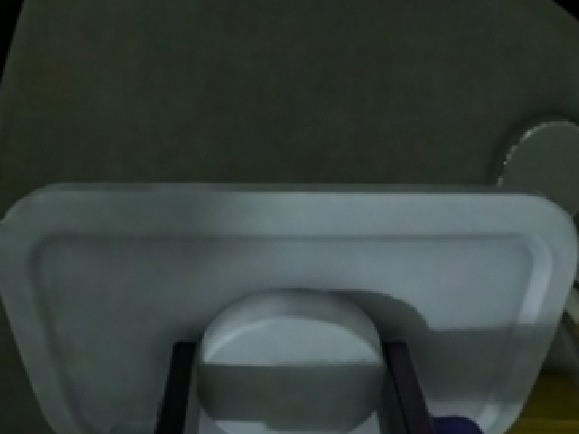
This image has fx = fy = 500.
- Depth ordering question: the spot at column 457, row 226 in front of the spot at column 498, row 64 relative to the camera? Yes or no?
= Yes.
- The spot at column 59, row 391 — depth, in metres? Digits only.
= 0.138
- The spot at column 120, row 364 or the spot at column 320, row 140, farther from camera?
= spot at column 320, row 140
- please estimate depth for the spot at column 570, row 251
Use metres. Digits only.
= 0.122
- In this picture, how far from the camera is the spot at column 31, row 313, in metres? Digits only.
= 0.124
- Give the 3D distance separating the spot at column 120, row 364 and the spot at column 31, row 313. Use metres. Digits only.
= 0.030
